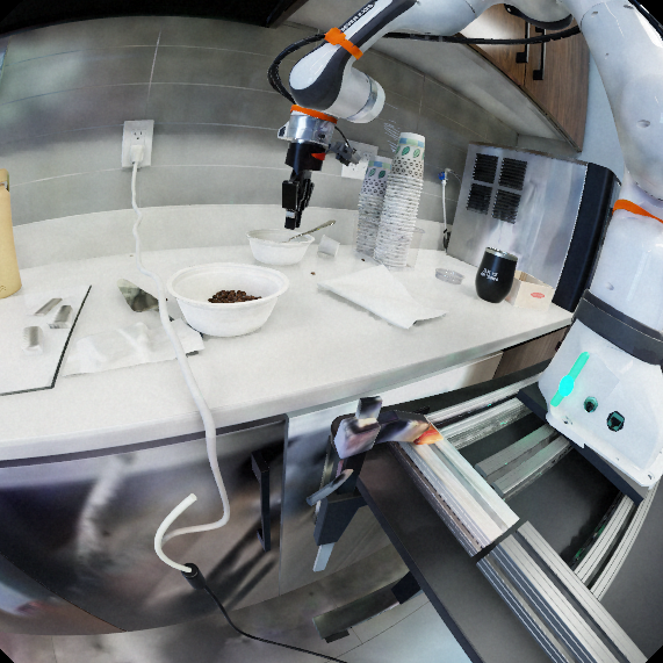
the light wooden box at x=520, y=294–the white napkins at x=369, y=287 distance ... 39.0 centimeters
far object the light wooden box at x=520, y=294 vs the yellow water bottle at x=1, y=274 ... the light wooden box
the point at x=469, y=250 depth ... 101.2 centimeters
